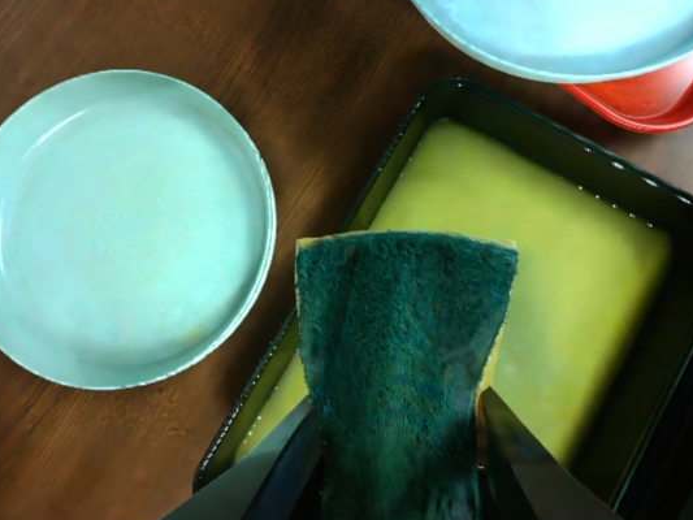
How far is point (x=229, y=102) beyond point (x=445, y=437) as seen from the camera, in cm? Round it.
Approx. 19 centimeters
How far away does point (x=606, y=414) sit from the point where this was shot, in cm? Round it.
Approx. 21 centimeters
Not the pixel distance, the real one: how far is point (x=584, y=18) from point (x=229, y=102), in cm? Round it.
Approx. 21 centimeters
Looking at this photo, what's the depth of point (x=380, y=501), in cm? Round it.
Approx. 7 centimeters
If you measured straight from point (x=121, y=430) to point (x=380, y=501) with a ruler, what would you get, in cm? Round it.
Approx. 25 centimeters
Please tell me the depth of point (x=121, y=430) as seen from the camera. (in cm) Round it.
Approx. 27 centimeters
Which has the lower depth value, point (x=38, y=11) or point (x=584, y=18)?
Point (x=584, y=18)
